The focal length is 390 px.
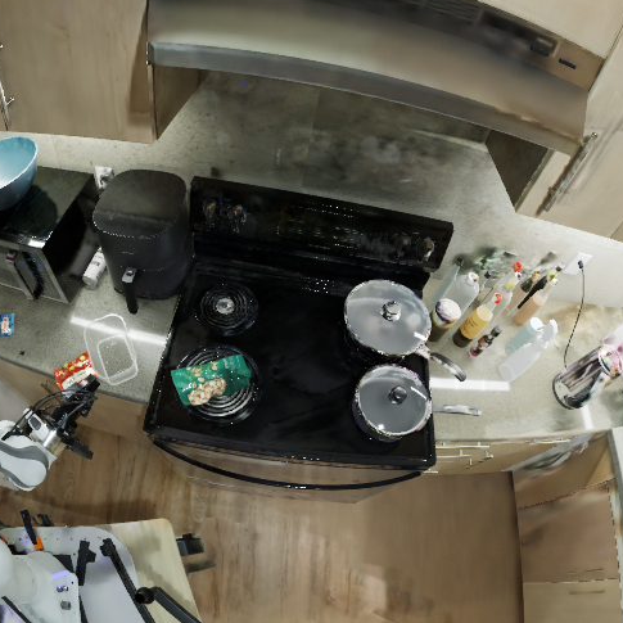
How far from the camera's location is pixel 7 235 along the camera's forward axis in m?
0.858

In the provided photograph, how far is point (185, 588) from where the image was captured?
77.2 cm

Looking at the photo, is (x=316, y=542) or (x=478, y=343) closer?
(x=478, y=343)

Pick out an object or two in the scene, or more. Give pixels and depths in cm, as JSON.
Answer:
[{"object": "clear plastic container", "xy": [120, 357], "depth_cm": 104.0}, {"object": "cabinet door", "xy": [73, 71], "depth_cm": 53.9}]

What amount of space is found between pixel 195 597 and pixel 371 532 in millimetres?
861

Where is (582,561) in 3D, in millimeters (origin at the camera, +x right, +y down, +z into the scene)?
(1036, 1077, 1092)

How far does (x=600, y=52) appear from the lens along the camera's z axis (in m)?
0.413

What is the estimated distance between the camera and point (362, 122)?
0.899 metres

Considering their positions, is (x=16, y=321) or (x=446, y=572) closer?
(x=16, y=321)

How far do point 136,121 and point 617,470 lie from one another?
1776mm

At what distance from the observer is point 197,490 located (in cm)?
164.4

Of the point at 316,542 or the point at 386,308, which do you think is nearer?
the point at 386,308

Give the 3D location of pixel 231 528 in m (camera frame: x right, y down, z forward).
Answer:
(-0.374, 0.989, 1.573)

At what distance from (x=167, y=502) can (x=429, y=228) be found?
159.8 centimetres

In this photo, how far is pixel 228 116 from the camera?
0.915 m

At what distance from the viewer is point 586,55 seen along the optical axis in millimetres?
427

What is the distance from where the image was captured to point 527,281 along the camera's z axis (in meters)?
1.199

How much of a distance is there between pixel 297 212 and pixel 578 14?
0.822 metres
